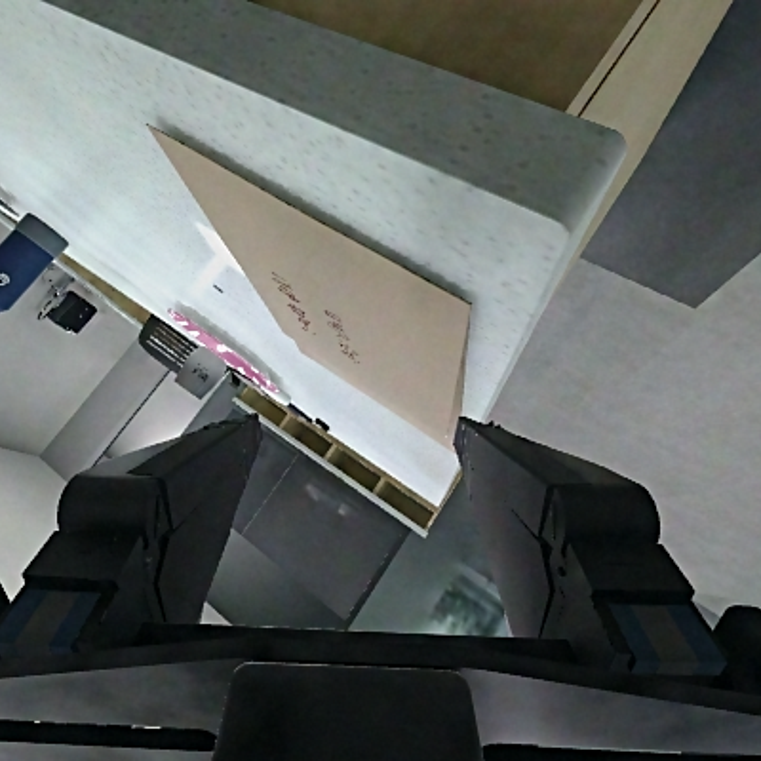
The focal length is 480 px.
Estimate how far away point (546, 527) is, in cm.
9.7
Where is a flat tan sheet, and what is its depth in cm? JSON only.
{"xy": [400, 316], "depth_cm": 22.1}
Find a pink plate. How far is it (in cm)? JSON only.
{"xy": [212, 345], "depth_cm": 87.5}
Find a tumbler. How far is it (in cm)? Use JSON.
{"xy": [196, 375], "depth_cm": 103.4}
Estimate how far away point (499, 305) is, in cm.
17.1
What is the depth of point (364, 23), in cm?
18.7
